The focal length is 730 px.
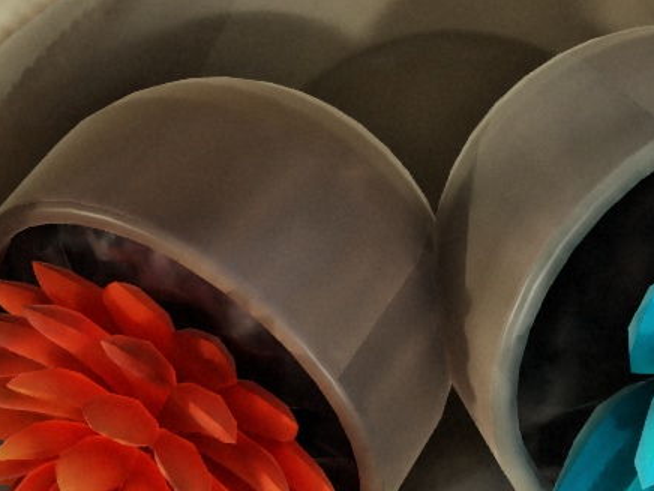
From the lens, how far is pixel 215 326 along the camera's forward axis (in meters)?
0.072

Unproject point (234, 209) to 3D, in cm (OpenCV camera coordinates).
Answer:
(-0.8, -0.3, 6.7)

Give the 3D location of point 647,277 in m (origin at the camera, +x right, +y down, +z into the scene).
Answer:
(0.029, 0.003, 0.063)

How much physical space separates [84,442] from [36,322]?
0.012m

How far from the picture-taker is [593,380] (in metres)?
0.067

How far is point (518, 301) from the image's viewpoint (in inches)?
2.38

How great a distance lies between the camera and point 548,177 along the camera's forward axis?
62mm

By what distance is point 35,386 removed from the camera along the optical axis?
6.1 cm

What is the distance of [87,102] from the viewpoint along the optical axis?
9.4 centimetres

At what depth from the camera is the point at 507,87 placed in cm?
11.5

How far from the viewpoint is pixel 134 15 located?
8.4cm

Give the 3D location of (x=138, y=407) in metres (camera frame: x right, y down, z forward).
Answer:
(-0.017, 0.014, 0.064)

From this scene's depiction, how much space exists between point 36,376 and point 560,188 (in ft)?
0.161

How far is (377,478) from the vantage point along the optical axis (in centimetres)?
7.1
